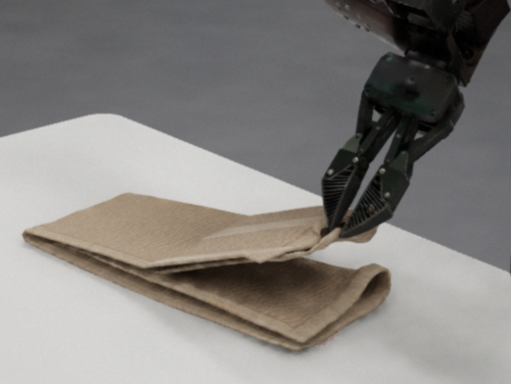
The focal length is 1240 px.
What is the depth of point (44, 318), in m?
1.256
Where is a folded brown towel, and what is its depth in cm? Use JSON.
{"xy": [287, 292], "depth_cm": 125.0}
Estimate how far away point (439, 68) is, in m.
1.146
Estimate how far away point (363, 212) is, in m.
1.149
